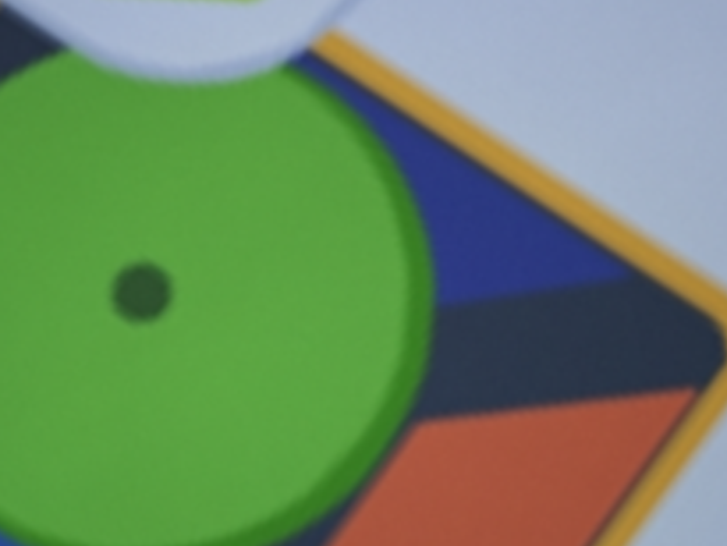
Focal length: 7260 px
What is the distance between the camera and the surface at [579, 193]?
53.9 centimetres
What is the distance between the camera and the surface at [108, 459]?
53.5 centimetres
What is the distance between the camera and the surface at [367, 299]?
53.8 centimetres
What is the distance between the camera and the surface at [395, 526]?
53.3 centimetres
What is the distance between the camera and the surface at [370, 182]?
54.0 centimetres
What is the distance between the camera and the surface at [342, 182]?
54.0 centimetres
